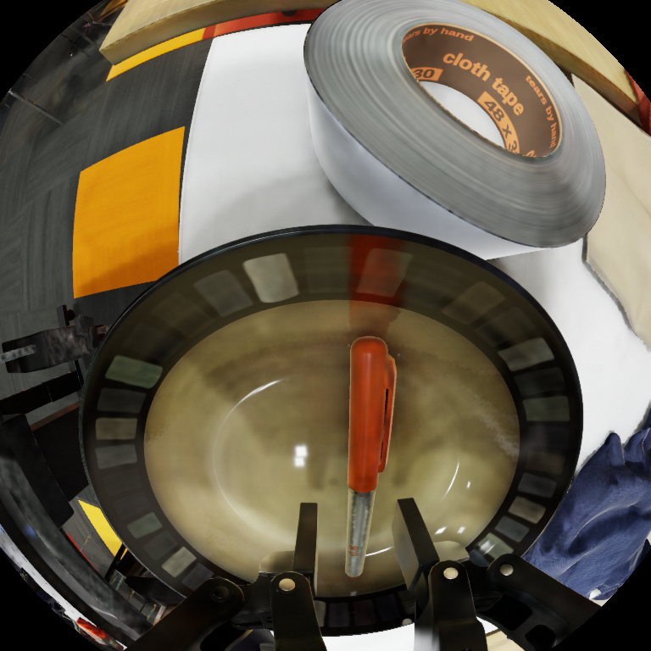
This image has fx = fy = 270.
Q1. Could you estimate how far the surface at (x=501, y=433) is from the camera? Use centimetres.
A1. The depth is 10 centimetres.

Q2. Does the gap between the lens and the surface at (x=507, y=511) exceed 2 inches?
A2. yes

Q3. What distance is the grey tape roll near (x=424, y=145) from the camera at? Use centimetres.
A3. The depth is 7 centimetres.

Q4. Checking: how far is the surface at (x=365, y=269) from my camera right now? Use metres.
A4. 0.07 metres from the camera.

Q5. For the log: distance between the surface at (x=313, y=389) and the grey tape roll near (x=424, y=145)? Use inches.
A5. Looks like 4 inches.

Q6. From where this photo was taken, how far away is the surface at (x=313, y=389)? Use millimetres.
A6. Its depth is about 107 millimetres.

